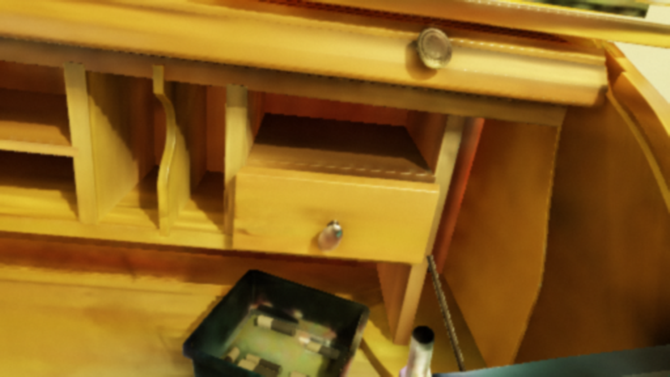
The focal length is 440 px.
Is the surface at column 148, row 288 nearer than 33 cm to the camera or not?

no

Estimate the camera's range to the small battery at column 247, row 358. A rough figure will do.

51 cm.

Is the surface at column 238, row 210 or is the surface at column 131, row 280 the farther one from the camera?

It would be the surface at column 131, row 280.

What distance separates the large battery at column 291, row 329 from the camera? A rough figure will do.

Roughly 56 cm.

